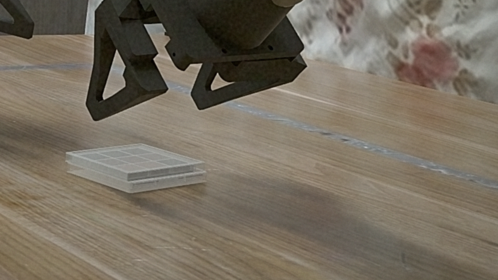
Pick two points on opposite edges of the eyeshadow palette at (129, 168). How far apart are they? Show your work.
True span ≈ 8.6 cm
Edges: (75, 174), (202, 161)
Apparent span = √((202 − 75)² + (174 − 161)²) = 128 px
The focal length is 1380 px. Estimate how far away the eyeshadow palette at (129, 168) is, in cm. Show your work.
Distance = focal length × true span ÷ apparent span = 1380 × 8.6 ÷ 128 = 92.7 cm
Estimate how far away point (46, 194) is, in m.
0.858
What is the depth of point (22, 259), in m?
0.717
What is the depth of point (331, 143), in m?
1.080
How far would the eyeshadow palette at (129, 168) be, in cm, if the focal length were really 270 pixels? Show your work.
Distance = focal length × true span ÷ apparent span = 270 × 8.6 ÷ 128 = 18.1 cm
